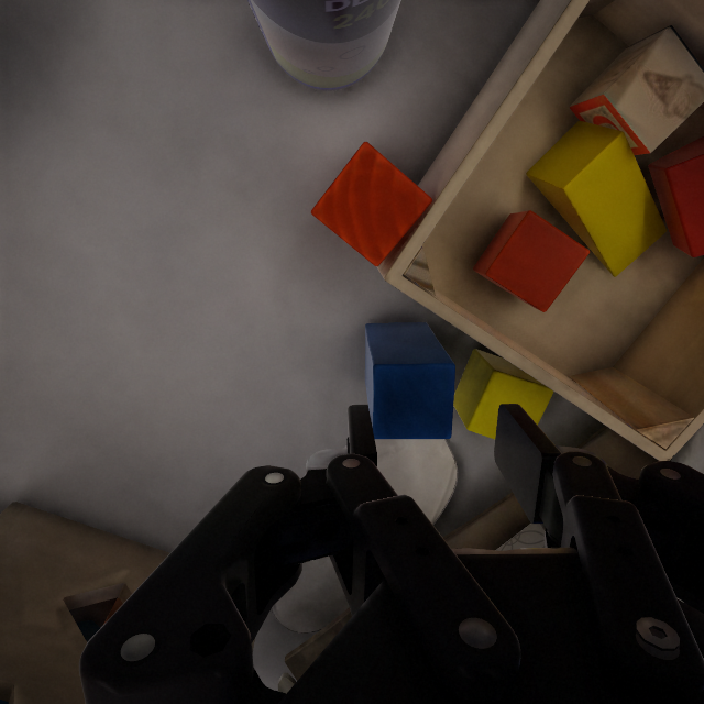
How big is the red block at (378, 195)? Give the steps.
Actual size ≈ 2.8 cm
Edge pixels: (342, 239), (399, 170)
Size in the image = sqrt((399 - 342)^2 + (239 - 170)^2) = 89 px
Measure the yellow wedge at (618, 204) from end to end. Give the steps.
Actual size ≈ 6.4 cm
Edge pixels: (561, 137), (652, 244)
Size in the image = sqrt((652 - 561)^2 + (244 - 137)^2) = 140 px
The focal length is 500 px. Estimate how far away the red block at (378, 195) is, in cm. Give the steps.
Distance from the camera = focal length * actual size / size in the image = 500 * 2.8 / 89 = 15.7 cm
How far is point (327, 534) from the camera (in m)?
0.119
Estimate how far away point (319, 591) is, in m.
0.277
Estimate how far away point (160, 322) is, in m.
0.233
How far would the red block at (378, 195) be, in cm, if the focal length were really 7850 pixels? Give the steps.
Distance from the camera = focal length * actual size / size in the image = 7850 * 2.8 / 89 = 247.0 cm
